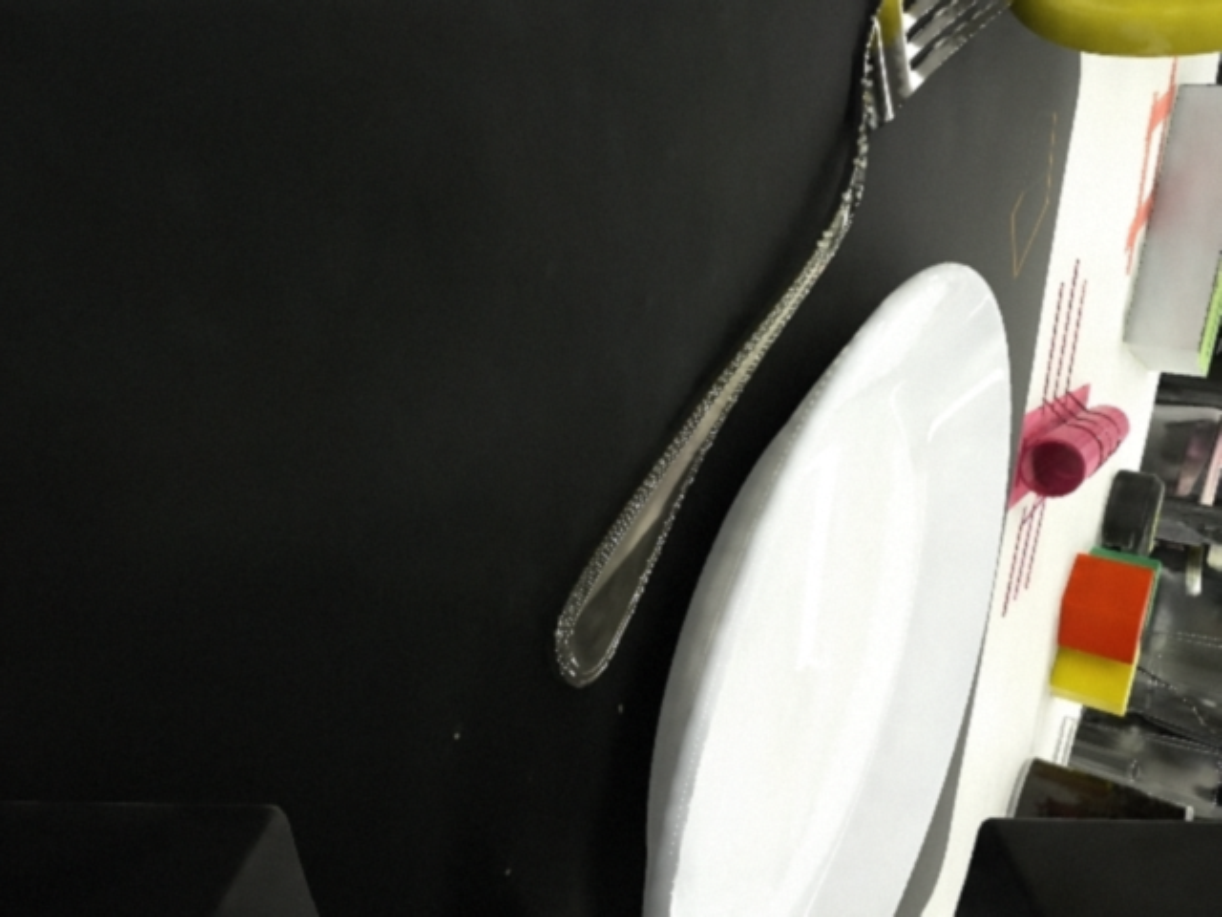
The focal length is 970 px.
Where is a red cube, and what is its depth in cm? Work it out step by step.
Location: (1104, 631)
Endpoints: (1092, 654), (1115, 561)
Apparent size = √((1115 - 1092)² + (654 - 561)²) = 96 px
Real size ≈ 6.7 cm
Distance from the camera = focal length × real size / apparent size = 970 × 6.7 / 96 = 67.7 cm
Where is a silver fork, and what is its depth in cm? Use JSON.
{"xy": [610, 608], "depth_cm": 14.4}
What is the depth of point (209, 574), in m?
0.089
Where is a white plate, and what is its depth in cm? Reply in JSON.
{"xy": [804, 738], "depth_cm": 22.2}
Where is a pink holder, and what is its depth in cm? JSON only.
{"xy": [1066, 459], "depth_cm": 48.8}
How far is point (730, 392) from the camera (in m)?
0.160
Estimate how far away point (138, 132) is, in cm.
7.6
